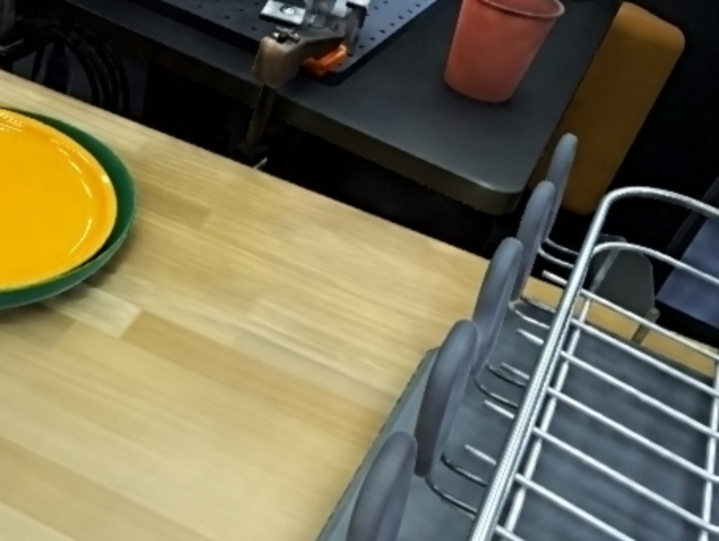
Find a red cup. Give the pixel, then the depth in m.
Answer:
(509, 18), 0.606 m

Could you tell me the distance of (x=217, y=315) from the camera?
44.8 cm

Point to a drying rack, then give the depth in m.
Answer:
(624, 480), 0.365 m

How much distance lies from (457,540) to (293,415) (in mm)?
100

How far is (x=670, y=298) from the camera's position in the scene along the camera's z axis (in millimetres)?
472

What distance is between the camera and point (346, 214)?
56.2cm

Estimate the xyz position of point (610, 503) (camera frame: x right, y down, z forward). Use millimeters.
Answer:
(113, 105, 394)

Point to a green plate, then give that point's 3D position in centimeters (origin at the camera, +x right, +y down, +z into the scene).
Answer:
(128,193), at (-14.3, -4.7, 48.2)

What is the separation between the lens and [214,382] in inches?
16.17

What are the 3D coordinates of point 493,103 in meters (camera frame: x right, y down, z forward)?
(0.109, -0.137, 0.665)

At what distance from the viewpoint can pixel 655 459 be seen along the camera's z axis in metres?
0.425

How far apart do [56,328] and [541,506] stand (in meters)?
0.250

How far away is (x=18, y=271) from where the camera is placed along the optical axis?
416mm

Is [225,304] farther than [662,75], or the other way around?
[662,75]

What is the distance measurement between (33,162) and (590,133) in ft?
5.137

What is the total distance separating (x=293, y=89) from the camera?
590 millimetres

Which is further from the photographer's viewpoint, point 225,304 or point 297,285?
point 297,285

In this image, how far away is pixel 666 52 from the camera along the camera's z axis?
171.8cm

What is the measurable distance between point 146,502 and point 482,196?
0.311 meters
